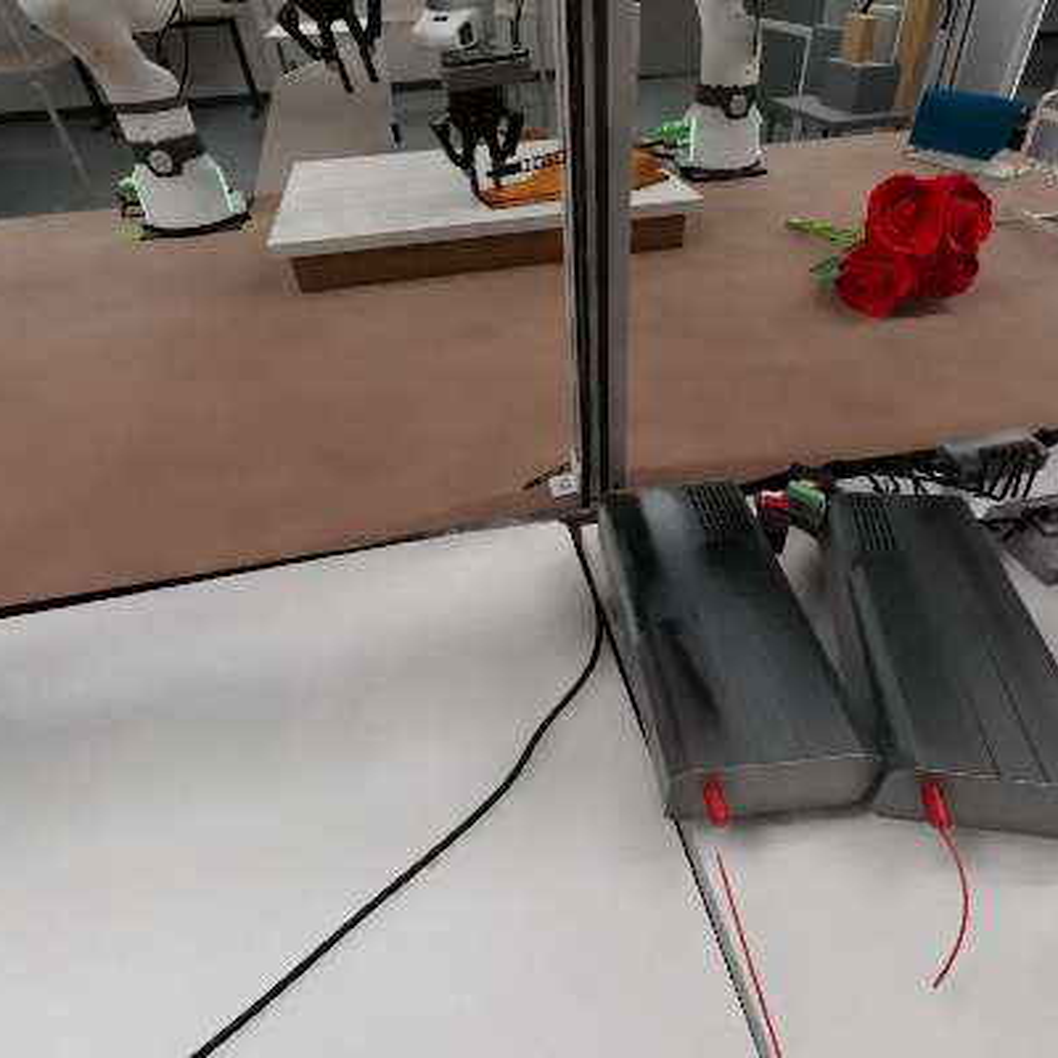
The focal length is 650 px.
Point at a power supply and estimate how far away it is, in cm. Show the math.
Location: (932, 564)
Opposite edges: (830, 497), (1016, 833)
Span in the image = sqrt((1016 - 830)^2 + (833 - 497)^2) = 384 px
True span: about 24.3 cm
Distance = focal length * true span / span in the image = 650 * 24.3 / 384 = 41.1 cm
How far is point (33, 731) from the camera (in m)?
0.437
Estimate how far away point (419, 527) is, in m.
0.567
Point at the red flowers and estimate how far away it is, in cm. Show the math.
Location: (929, 223)
Opposite edges: (877, 185), (922, 298)
Span in the image = sqrt((922 - 877)^2 + (298 - 185)^2) = 122 px
True span: about 15.9 cm
Distance = focal length * true span / span in the image = 650 * 15.9 / 122 = 84.7 cm
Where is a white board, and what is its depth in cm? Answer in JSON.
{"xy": [424, 191], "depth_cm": 106.9}
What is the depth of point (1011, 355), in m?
0.766
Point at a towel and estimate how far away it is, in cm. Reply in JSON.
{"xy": [935, 117], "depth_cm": 134.8}
